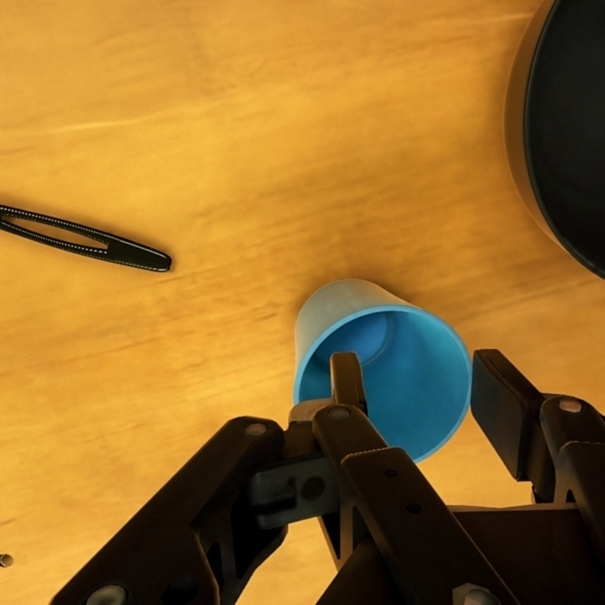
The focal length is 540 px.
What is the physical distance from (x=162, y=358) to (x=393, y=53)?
0.655ft

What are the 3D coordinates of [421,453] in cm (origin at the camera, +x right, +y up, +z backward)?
(5.3, -6.7, -24.2)

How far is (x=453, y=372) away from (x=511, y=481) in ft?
0.512

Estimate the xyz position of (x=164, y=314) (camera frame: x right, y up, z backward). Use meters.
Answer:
(-0.075, -0.007, -0.295)

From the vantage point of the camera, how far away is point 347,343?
0.309m

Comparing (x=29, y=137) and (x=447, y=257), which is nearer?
(x=29, y=137)

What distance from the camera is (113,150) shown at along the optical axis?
0.878 ft

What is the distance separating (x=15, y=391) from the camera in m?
0.298

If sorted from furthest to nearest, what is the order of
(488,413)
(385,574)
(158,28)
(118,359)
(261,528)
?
1. (118,359)
2. (158,28)
3. (488,413)
4. (261,528)
5. (385,574)

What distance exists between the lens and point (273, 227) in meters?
0.289

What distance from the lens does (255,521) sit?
0.115 meters

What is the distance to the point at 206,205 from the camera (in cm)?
28.1

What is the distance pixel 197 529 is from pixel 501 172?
0.867 ft

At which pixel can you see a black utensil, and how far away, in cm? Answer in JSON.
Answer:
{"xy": [115, 253], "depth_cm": 27.7}

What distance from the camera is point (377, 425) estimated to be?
26.7 centimetres

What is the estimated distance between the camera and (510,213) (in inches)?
11.89

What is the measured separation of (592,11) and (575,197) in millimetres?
91

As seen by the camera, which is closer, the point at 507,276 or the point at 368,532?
the point at 368,532
